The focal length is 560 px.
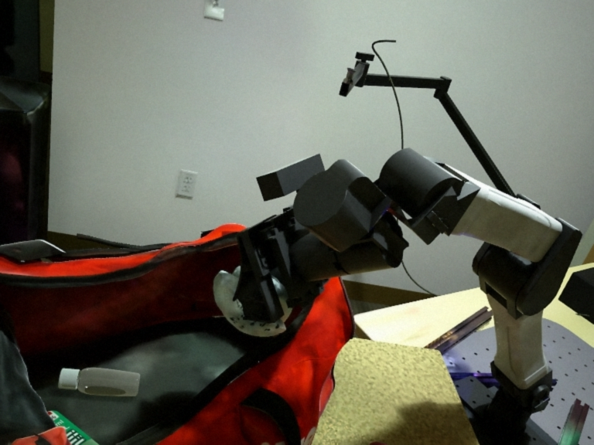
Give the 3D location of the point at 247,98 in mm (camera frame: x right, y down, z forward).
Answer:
(-189, -471, 2134)

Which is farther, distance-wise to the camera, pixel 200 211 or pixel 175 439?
pixel 200 211

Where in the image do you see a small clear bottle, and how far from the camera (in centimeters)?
(116, 387), 70.5 centimeters

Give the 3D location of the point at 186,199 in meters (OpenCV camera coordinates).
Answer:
(-0.458, -0.094, 2.321)

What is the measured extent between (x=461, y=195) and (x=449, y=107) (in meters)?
1.137

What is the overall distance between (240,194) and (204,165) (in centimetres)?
19.2

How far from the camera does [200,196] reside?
231.9cm

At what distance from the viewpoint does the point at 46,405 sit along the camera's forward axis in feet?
2.246

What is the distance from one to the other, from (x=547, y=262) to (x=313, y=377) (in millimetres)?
309

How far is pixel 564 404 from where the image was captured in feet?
3.560

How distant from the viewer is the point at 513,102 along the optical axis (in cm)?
221.0

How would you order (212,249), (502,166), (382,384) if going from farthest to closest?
(502,166), (382,384), (212,249)

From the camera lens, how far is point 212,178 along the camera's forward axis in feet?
7.487

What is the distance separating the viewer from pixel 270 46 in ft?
6.717

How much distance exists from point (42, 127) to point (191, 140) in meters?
0.600

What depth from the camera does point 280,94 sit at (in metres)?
2.135

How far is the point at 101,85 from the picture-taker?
207.5cm

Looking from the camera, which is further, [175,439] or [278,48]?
[278,48]
